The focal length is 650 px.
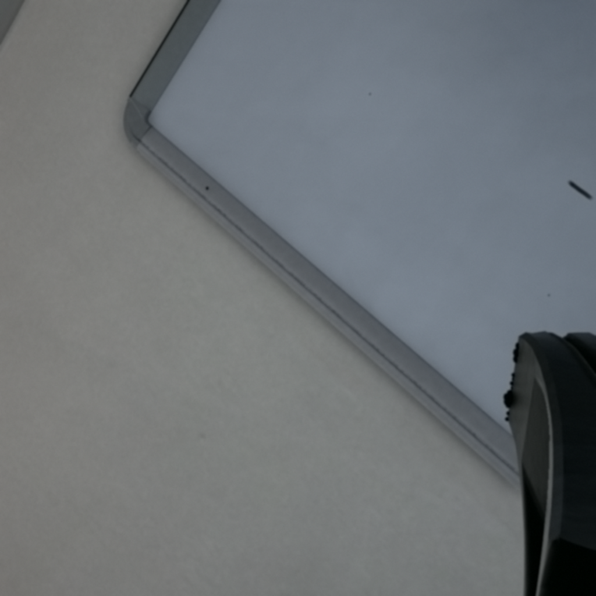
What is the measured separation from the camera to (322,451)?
33.7 centimetres

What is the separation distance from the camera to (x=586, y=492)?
0.068 m

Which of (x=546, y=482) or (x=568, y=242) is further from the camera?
(x=568, y=242)

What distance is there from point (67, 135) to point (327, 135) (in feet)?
0.587

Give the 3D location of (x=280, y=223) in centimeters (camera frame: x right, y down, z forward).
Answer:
(-0.9, -3.8, 33.2)

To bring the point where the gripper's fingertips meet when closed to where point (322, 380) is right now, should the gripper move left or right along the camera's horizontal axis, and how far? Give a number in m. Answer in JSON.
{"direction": "left", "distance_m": 0.034}

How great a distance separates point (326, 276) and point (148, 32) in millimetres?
186

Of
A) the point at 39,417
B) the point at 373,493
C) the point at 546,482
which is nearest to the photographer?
the point at 546,482

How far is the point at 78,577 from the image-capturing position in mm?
400

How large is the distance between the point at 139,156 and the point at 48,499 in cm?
22.1

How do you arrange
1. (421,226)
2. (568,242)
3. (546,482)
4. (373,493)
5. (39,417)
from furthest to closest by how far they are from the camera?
(39,417) → (373,493) → (421,226) → (568,242) → (546,482)

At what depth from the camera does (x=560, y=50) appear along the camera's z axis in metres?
0.280

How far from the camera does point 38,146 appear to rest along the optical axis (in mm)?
414

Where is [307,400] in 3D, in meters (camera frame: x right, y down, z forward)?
(0.005, 0.053, 0.341)

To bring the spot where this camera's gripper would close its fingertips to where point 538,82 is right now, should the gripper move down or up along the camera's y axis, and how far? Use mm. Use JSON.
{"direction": "up", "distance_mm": 107}

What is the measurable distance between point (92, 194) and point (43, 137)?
5.5 cm

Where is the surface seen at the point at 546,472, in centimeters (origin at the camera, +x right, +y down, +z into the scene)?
(3.9, 2.8, 10.3)

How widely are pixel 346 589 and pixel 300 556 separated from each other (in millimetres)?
29

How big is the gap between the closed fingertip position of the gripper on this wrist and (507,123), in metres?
0.194

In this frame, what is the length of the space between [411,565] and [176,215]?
0.735 ft

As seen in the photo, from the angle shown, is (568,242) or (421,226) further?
(421,226)

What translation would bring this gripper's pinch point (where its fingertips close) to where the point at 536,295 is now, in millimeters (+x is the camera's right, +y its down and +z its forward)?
(57, -15, 160)

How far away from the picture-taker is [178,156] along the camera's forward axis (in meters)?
0.354

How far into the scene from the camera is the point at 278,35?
33.3 centimetres

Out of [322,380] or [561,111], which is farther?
[322,380]

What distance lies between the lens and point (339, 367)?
13.13 inches

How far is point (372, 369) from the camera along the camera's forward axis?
1.071 ft
